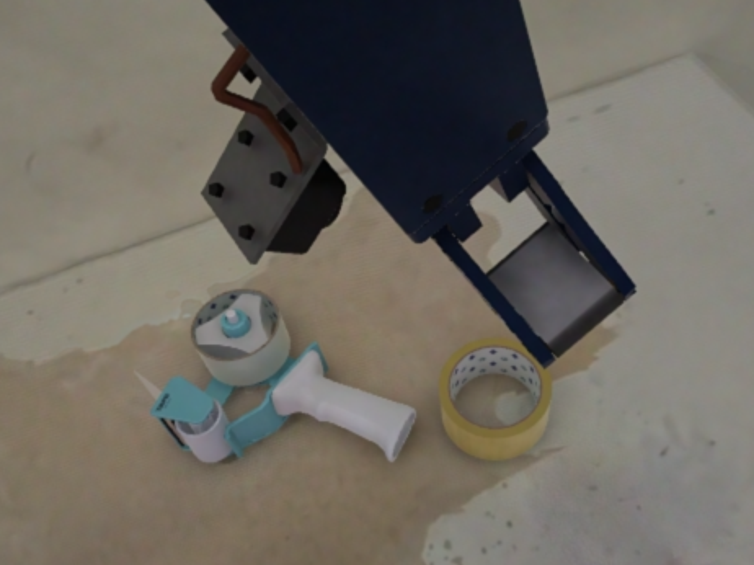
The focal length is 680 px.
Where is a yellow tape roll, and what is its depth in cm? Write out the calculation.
Position in the image: (457, 427)
Edges: (495, 338), (495, 460)
Size in pixels = 460 - 338 = 122 px
Real size ~ 10.4 cm
Distance from the camera = focal length * real size / size in pixels = 680 * 10.4 / 122 = 58.0 cm
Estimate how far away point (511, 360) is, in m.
0.606
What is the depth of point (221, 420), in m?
0.563
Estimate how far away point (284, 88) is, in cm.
9.7
